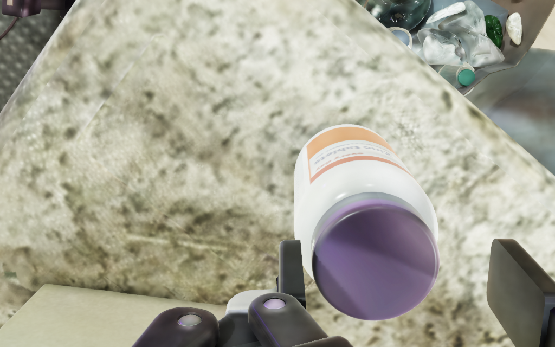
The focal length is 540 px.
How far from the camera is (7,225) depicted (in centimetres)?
28.1

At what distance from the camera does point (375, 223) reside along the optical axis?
16.2cm

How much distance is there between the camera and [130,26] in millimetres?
252

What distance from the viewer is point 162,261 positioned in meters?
0.284

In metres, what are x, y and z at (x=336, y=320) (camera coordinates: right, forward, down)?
(0.032, 0.291, 0.079)

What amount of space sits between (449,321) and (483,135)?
0.333 ft

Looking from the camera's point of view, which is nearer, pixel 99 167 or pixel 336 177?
pixel 336 177

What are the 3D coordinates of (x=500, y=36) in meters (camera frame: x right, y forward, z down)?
(0.363, 0.883, -0.223)

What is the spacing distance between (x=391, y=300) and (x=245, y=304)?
5.8 centimetres

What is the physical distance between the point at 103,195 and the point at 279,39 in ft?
0.386

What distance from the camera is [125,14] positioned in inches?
9.86

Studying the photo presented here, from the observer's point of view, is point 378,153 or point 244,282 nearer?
point 378,153

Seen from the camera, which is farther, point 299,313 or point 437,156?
point 437,156

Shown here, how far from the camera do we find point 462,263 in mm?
280

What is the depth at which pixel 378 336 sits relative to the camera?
0.293m

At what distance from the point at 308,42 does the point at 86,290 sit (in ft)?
0.562

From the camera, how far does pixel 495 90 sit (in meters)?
1.001
